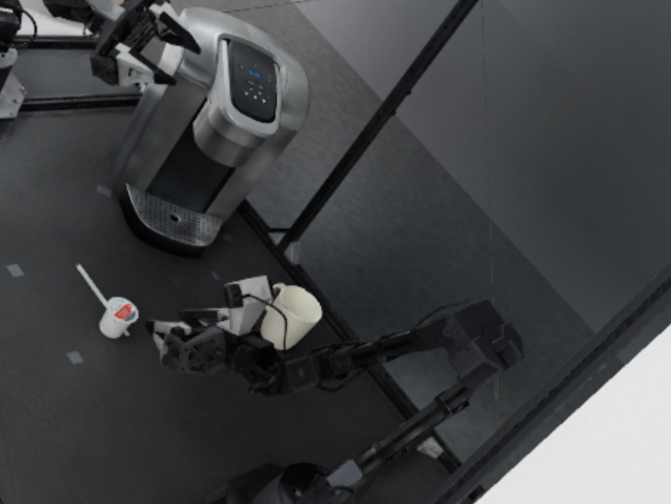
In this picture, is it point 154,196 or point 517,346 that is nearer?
point 517,346

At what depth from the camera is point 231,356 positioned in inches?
56.08

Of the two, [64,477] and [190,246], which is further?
[190,246]

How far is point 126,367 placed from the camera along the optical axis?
1.54m

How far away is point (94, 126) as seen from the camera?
1.92 m

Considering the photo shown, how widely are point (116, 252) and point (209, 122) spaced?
0.868 ft

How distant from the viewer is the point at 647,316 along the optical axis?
74.5 centimetres

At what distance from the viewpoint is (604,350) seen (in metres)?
0.77

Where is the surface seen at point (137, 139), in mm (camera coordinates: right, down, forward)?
(-331, -189, 1748)

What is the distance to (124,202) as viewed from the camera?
1.78m

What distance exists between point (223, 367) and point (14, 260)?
1.253 ft

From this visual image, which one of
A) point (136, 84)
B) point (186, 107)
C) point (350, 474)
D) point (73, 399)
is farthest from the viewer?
point (136, 84)

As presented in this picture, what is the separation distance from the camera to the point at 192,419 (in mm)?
1543

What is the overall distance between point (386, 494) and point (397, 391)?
0.22 m

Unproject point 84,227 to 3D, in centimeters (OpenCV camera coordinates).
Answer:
(-41.0, -4.0, 170.8)

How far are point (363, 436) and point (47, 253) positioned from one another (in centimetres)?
58.6

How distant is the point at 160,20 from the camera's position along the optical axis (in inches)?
59.32
